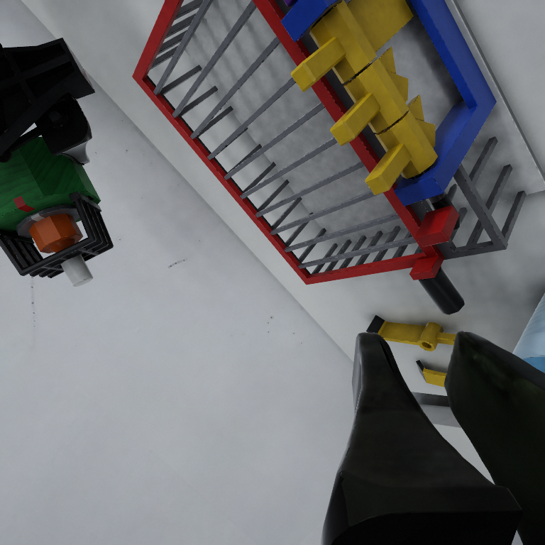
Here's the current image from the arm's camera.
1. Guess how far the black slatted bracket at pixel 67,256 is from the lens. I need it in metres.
I'd estimate 0.245 m.
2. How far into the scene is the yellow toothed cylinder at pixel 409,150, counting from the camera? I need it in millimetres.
174 mm.
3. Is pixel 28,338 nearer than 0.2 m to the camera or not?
nope
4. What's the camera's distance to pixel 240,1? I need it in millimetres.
Maybe 263 mm.
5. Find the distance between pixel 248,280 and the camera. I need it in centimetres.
50.9 cm from the camera.
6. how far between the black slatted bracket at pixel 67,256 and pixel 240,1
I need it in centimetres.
Approximately 21.2 cm.
